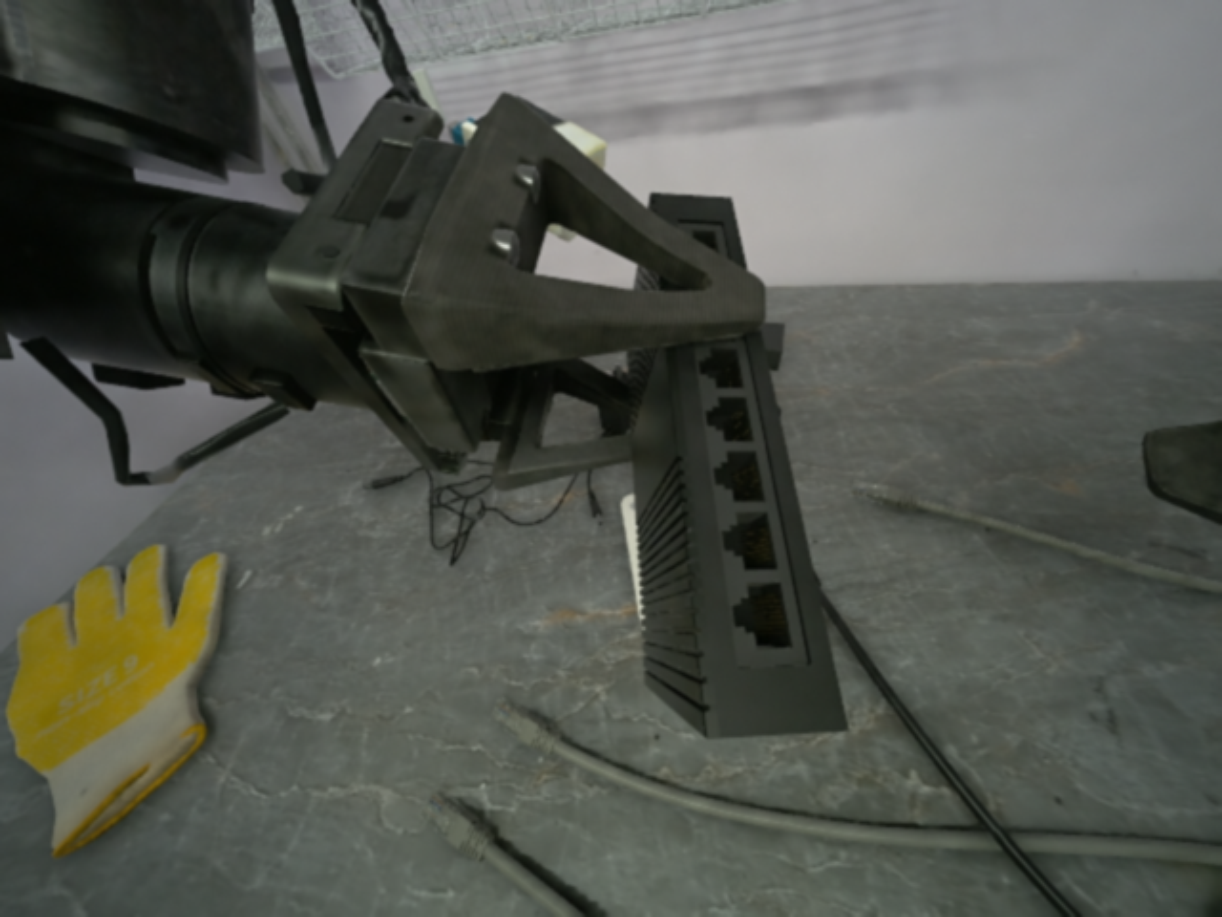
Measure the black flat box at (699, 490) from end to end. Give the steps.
True size ≈ 8.1 cm
Edge pixels: (668, 348), (753, 737)
Apparent size = sqrt((753 - 668)^2 + (737 - 348)^2) = 398 px
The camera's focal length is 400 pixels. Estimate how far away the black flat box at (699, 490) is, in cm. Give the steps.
Depth = focal length * true size / apparent size = 400 * 8.1 / 398 = 8.1 cm
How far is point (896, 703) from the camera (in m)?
0.208
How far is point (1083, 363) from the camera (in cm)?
36.8
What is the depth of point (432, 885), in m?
0.199
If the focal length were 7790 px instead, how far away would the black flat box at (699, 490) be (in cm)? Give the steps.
Depth = focal length * true size / apparent size = 7790 * 8.1 / 398 = 158.5 cm
